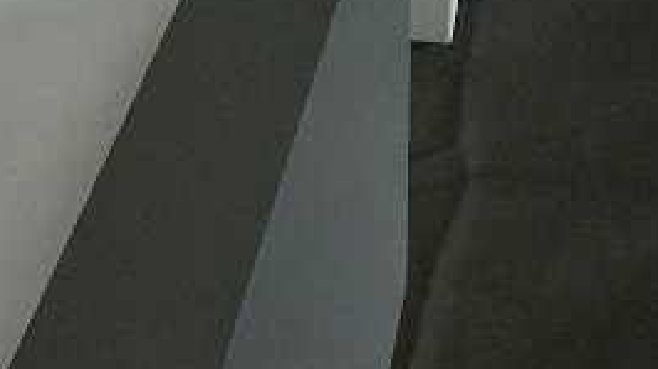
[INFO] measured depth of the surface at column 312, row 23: 186 millimeters
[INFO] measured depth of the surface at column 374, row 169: 242 millimeters
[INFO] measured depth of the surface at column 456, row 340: 878 millimeters
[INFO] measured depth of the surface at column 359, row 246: 232 millimeters
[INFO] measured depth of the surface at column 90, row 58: 193 millimeters
